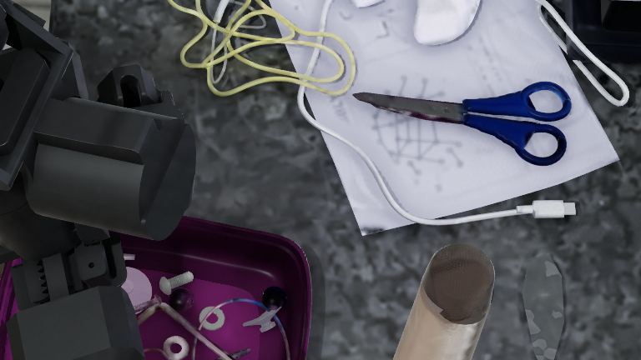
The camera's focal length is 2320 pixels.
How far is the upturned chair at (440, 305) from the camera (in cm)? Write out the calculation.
Real span ≈ 2.4 cm
Edge pixels: (416, 296), (484, 321)
Span in pixels = √((484 - 416)² + (321 - 296)²) = 72 px
Depth = focal length · real span / span in pixels = 2320 · 2.4 / 72 = 77.3 cm
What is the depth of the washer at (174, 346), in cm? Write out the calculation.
Real span ≈ 1.4 cm
Edge pixels: (167, 339), (185, 357)
Span in pixels = √((185 - 167)² + (357 - 339)²) = 25 px
Depth = focal length · real span / span in pixels = 2320 · 1.4 / 25 = 129.9 cm
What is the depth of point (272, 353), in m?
1.287
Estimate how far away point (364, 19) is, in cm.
138.8
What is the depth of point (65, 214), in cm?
106.0
